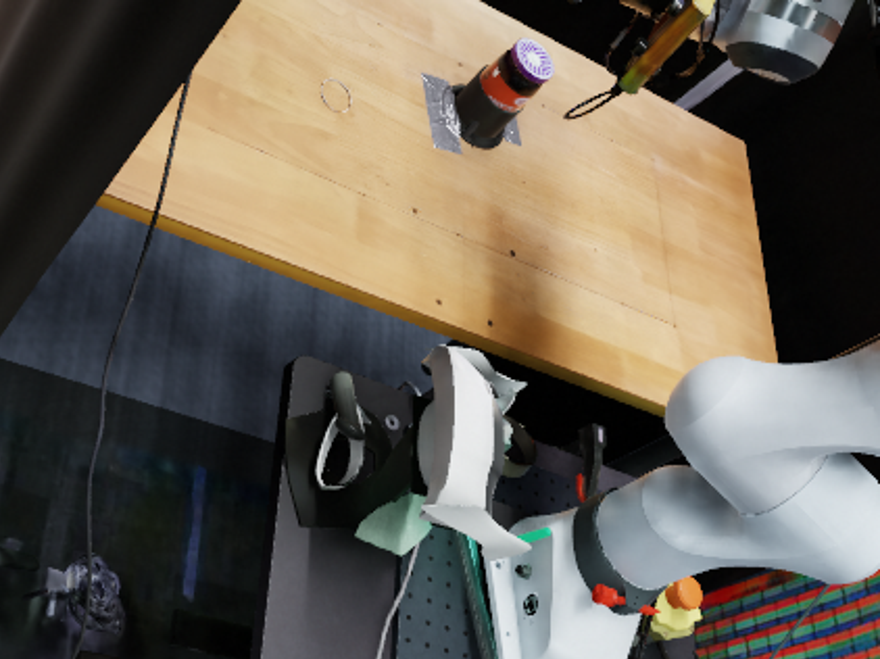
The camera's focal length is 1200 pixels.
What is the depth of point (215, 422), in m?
2.31
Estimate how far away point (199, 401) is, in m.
2.31
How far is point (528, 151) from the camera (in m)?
1.74
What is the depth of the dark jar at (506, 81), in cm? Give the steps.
Actual size ≈ 6.8 cm
Edge pixels: (490, 64), (525, 102)
Size in the image = sqrt((525 - 490)^2 + (102 - 64)^2) = 52 px
Distance from the camera = focal length * actual size / size in the image = 1200 * 6.8 / 52 = 156.9 cm
